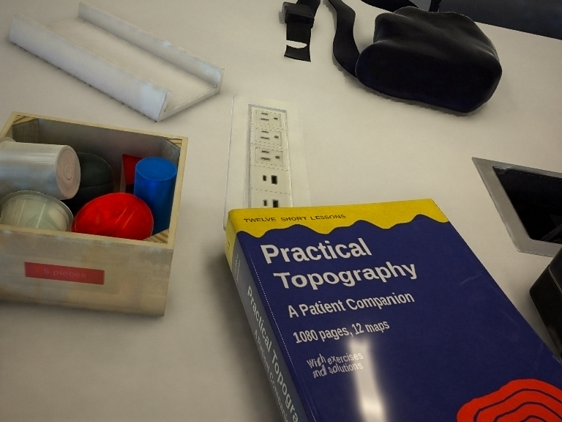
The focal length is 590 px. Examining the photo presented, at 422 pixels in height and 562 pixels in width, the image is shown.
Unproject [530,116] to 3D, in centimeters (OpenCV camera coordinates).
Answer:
(34.2, -13.0, 80.9)

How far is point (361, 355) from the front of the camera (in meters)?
0.355

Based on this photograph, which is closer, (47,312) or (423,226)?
(47,312)

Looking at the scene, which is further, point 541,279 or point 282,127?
point 282,127

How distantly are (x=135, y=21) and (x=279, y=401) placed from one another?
1.910 ft

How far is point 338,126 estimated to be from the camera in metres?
0.667

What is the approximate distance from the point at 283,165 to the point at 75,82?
239 mm

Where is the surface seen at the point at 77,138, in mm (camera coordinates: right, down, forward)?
(-157, -56, 455)

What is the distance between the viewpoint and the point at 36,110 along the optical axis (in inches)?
22.09

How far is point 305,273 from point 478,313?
0.123 m

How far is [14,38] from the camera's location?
65.1 centimetres

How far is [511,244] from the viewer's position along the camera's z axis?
559 mm

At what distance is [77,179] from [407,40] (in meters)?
0.521

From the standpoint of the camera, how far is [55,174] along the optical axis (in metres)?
0.388

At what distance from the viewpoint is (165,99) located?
0.583 m

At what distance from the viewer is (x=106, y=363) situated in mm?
364

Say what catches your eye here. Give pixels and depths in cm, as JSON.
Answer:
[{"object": "white tray", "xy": [119, 62], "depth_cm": 65.6}, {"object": "black bag", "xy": [431, 74], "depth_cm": 73.6}, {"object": "silvery container", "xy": [28, 168], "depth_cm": 38.8}]

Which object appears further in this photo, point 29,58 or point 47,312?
point 29,58
